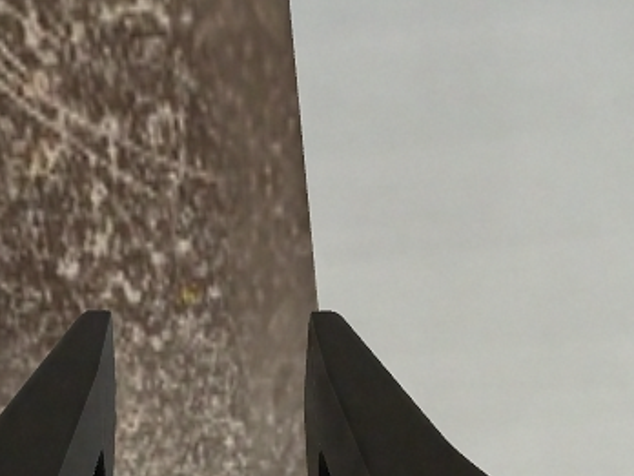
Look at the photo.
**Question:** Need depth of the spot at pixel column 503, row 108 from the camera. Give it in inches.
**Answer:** approx. 9 inches

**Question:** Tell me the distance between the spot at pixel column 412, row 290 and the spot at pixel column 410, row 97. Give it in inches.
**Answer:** approx. 2 inches

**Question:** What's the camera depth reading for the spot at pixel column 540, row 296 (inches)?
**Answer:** approx. 10 inches

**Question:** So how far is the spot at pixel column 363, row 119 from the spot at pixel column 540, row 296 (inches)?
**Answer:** approx. 2 inches

